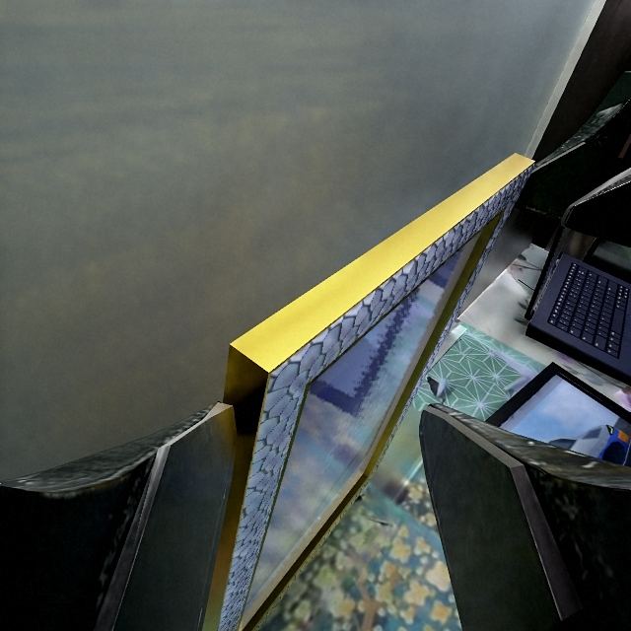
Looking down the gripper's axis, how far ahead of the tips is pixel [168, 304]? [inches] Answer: 3.5
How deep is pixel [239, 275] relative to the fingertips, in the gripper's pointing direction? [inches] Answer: 4.9
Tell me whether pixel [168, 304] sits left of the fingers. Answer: Yes
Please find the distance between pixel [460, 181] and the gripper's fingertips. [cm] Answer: 41.2
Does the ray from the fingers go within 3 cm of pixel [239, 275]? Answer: No
